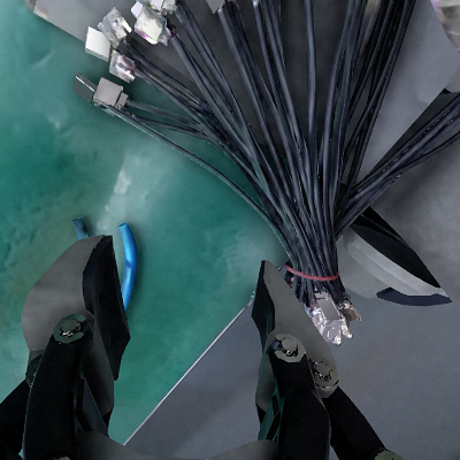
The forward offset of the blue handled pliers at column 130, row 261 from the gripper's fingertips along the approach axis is three inches.
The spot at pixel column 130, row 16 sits seven inches from the camera.
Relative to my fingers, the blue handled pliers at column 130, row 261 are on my left.
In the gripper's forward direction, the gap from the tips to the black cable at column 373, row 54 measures four inches.
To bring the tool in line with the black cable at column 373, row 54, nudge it right.
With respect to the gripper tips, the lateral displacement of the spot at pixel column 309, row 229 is three inches right.
